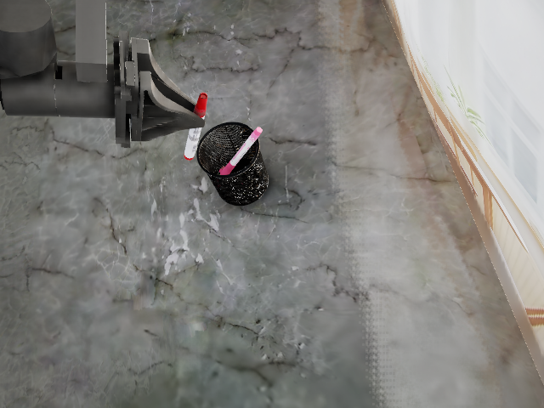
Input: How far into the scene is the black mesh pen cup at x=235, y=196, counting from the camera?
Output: I'd estimate 75.5 cm.
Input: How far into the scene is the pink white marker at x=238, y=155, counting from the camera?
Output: I'd estimate 73.6 cm.
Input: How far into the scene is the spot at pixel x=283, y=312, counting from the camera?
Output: I'd estimate 69.9 cm.
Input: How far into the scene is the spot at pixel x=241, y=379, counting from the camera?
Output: I'd estimate 66.9 cm.
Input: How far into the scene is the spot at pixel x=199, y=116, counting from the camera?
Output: I'd estimate 59.5 cm.
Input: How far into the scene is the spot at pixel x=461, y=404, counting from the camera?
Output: I'd estimate 61.5 cm.
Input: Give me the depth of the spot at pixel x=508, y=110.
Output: It's roughly 38.0 cm from the lens.
